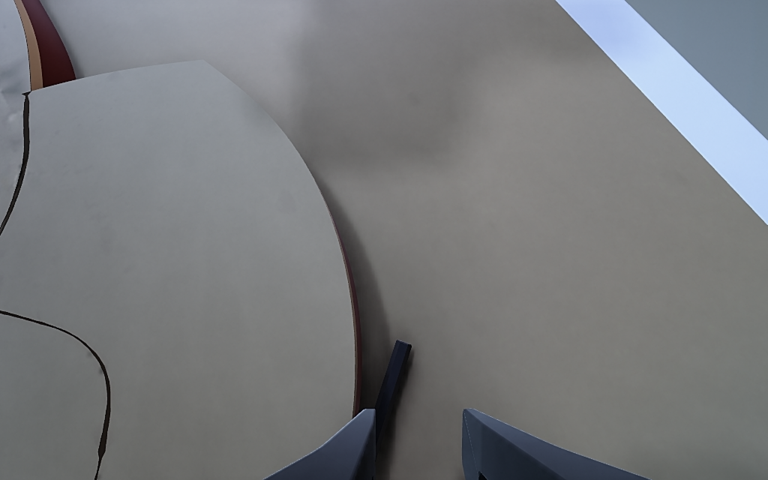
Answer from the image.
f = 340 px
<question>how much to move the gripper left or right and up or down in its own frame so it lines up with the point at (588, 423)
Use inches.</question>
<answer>2.9in to the right, then 1.1in down</answer>
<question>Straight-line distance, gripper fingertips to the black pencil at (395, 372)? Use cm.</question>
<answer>approximately 5.5cm</answer>
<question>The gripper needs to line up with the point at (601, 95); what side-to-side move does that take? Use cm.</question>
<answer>10.3cm to the right</answer>
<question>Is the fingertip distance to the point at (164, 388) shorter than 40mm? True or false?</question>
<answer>false</answer>
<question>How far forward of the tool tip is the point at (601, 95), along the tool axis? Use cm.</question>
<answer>approximately 9.9cm</answer>
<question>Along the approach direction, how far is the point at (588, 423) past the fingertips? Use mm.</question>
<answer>approximately 49mm</answer>
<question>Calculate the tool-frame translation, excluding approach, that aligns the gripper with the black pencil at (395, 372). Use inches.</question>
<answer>0.2in to the left, then 0.4in down</answer>
